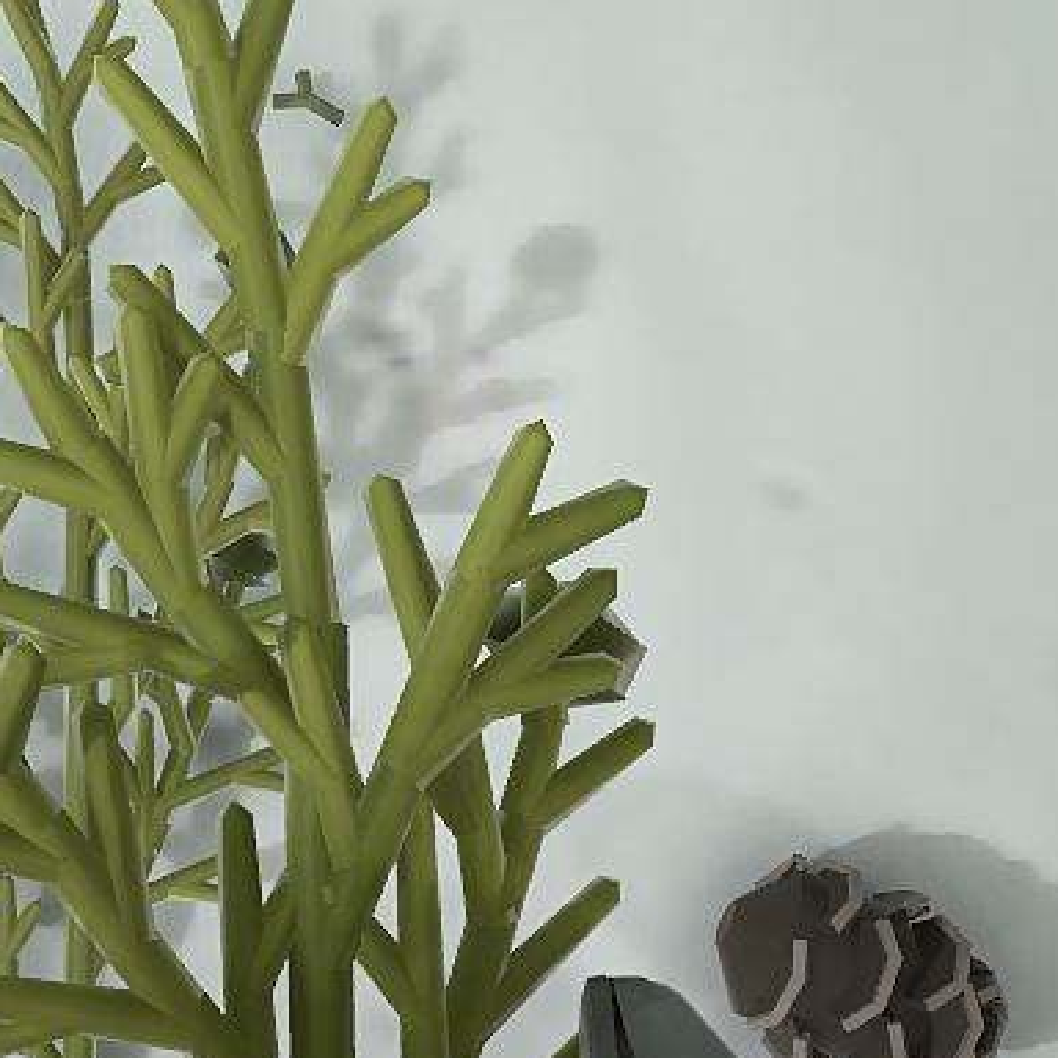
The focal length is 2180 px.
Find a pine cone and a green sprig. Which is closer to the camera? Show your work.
Pine cone: at (825, 946), depth ≈ 18.0 cm
Green sprig: at (337, 852), depth ≈ 9.2 cm
Depths: 9.2 < 18.0
Closer to the camera: green sprig
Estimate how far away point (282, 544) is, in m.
0.09
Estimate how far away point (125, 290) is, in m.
0.09
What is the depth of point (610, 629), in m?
0.10
